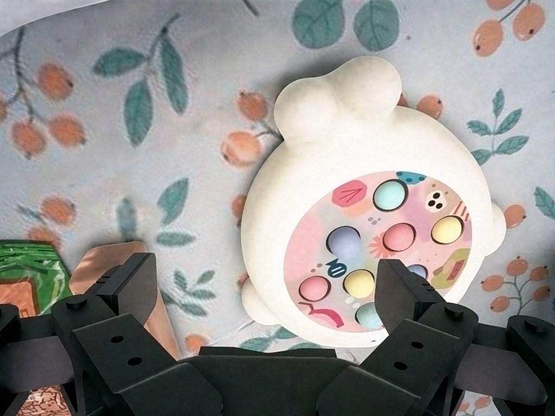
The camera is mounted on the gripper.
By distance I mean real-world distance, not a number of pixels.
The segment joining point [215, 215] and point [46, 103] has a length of 13.5 centimeters.
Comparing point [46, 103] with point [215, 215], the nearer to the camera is point [46, 103].
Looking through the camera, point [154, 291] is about 14.5 centimeters away.
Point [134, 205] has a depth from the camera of 28.6 centimeters.
